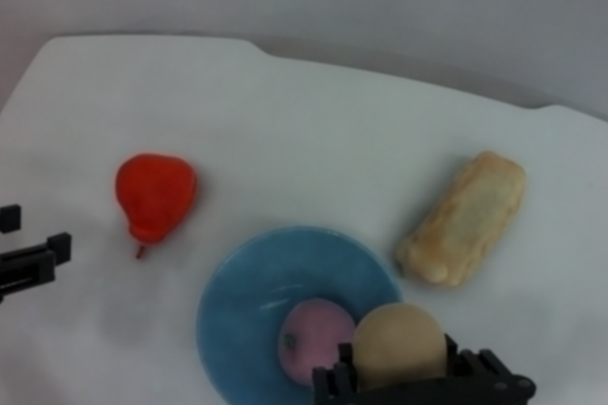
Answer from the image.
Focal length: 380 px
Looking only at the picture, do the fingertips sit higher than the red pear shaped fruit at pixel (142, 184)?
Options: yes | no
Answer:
no
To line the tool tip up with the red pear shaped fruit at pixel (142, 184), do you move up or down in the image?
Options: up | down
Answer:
up
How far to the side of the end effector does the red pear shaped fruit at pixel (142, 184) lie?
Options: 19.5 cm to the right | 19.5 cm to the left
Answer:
19.5 cm to the left
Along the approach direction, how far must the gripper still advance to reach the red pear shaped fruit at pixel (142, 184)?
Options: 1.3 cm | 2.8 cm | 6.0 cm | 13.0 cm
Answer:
13.0 cm
